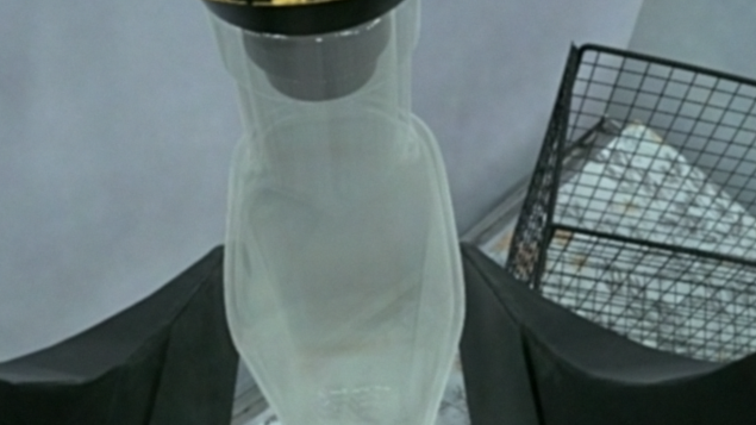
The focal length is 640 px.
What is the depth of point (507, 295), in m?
0.10
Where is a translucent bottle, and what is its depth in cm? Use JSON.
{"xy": [336, 138], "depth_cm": 8.3}
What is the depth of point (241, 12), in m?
0.07
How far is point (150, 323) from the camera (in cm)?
9.2
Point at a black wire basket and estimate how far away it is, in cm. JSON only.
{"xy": [574, 57], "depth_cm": 28.7}
